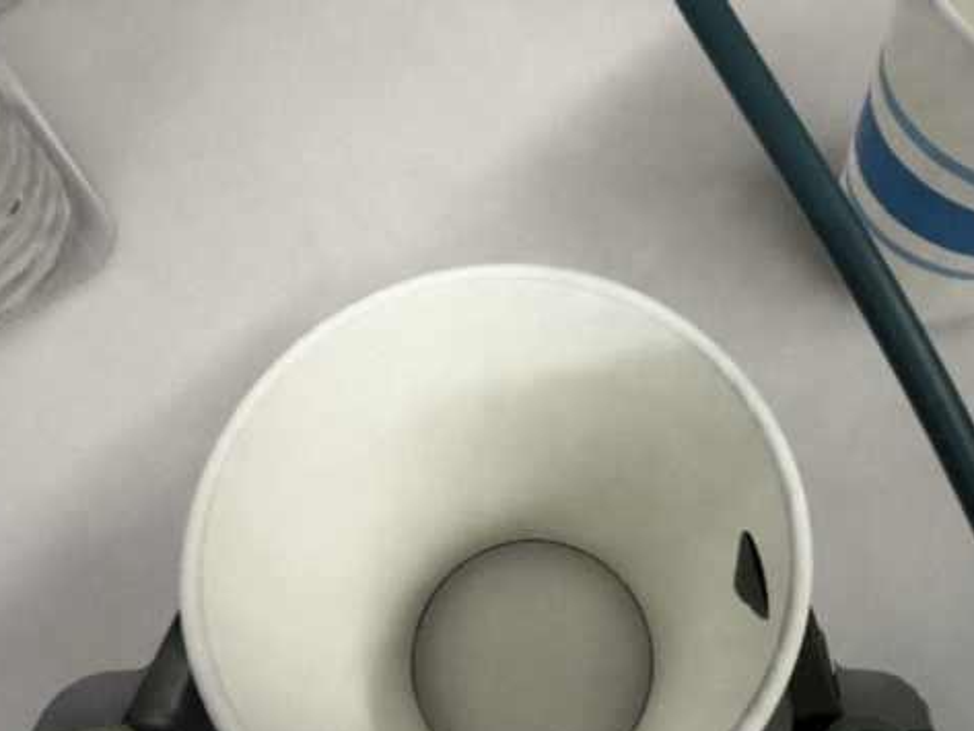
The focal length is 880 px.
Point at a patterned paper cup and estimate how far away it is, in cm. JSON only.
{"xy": [346, 552], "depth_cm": 17.5}
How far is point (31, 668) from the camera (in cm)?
23.5
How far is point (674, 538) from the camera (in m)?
0.182
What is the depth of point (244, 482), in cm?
13.6
